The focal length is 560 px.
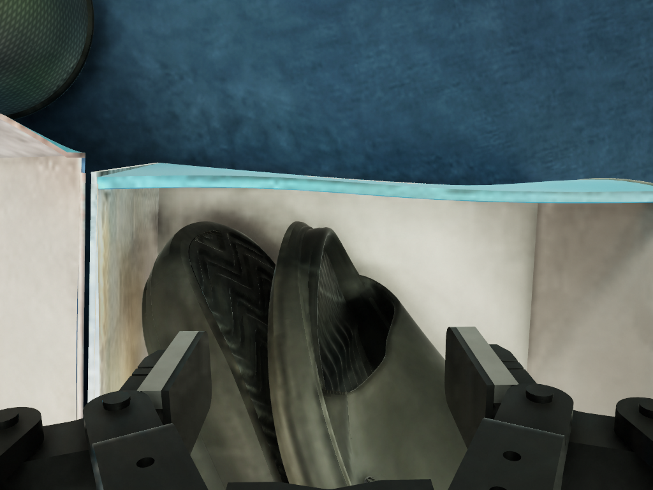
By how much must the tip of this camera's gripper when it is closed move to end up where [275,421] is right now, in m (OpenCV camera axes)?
(-0.017, 0.026, 0.034)

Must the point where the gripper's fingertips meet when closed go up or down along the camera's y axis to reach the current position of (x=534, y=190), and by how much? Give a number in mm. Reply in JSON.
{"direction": "up", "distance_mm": 51}

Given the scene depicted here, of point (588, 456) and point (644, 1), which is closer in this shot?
point (588, 456)

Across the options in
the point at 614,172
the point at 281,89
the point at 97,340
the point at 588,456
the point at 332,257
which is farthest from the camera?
the point at 614,172

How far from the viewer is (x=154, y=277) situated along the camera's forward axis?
0.659 feet

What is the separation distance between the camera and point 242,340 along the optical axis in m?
0.203

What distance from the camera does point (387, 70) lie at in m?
0.280

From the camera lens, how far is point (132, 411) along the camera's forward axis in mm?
104

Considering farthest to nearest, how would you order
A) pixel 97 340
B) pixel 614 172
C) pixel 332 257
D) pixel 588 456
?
pixel 614 172
pixel 332 257
pixel 97 340
pixel 588 456

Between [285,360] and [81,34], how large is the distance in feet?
0.528

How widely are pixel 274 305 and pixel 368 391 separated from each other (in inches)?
1.72

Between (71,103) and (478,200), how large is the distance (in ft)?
0.640

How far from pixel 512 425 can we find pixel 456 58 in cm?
23.3

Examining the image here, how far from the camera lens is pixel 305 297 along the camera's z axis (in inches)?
7.83

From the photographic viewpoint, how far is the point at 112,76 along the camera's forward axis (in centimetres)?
26.6

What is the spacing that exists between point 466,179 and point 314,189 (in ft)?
0.442

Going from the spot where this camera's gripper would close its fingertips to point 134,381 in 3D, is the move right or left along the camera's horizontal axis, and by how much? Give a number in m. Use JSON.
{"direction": "left", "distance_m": 0.044}

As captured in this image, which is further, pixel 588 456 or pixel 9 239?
pixel 9 239

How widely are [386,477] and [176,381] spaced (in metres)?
0.101

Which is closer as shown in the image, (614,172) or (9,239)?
(9,239)

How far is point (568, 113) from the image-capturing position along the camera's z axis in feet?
0.957

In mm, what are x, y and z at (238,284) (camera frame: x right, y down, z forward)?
(-34, 15, 218)

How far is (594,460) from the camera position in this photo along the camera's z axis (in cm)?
10.0

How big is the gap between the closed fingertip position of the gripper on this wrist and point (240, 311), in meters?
0.069

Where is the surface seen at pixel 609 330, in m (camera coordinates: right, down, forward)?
(0.114, 0.034, 0.227)

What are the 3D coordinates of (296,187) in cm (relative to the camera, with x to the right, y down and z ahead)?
(-0.9, -1.8, 17.8)

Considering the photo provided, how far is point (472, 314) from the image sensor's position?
0.291m
